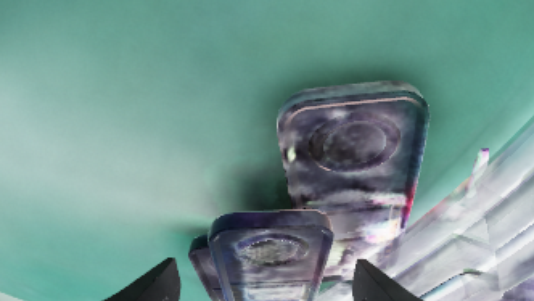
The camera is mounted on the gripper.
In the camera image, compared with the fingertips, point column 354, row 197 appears higher.
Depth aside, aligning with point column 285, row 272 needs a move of 0.8cm to the right and 1.8cm down.
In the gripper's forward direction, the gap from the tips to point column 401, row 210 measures 1.8cm.
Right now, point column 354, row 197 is 4.2cm from the gripper tips.
